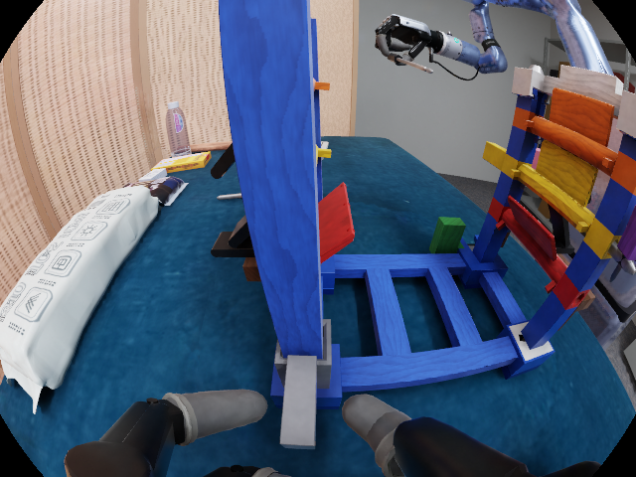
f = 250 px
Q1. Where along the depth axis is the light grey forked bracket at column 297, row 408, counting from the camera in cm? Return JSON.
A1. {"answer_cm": 8.9}

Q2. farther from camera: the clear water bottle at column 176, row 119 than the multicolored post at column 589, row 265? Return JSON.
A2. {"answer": true}

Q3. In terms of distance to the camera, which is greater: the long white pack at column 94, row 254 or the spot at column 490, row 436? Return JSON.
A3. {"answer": "long white pack at column 94, row 254"}

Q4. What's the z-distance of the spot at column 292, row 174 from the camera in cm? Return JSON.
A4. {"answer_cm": 6.1}

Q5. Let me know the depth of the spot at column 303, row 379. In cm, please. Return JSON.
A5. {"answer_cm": 10.0}

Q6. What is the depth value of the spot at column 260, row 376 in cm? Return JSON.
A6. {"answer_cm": 16.9}

